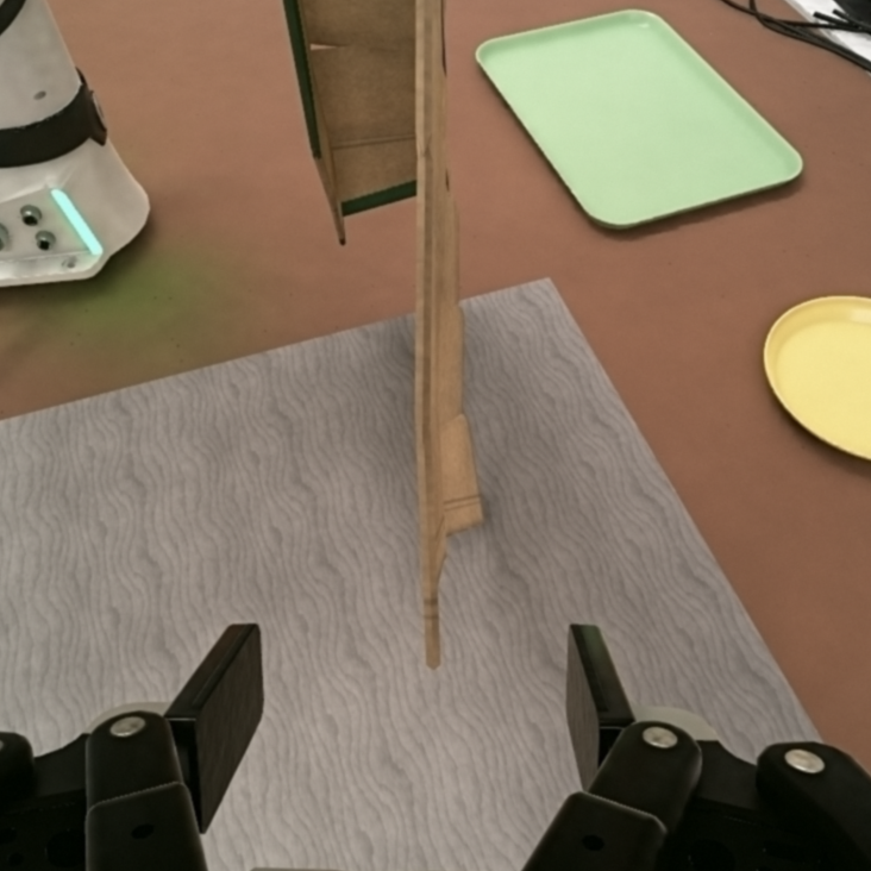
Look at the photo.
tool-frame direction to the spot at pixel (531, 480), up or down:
down
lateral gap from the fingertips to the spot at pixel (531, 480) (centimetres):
right: 5.4
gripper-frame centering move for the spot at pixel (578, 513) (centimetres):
right: 8.5, down: 6.5
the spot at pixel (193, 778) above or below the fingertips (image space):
below
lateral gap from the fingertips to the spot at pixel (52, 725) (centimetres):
left: 22.4
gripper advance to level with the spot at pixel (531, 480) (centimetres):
34.4
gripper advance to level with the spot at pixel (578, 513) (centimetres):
32.7
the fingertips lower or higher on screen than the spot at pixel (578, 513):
lower
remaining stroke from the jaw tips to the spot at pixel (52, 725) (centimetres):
22.5
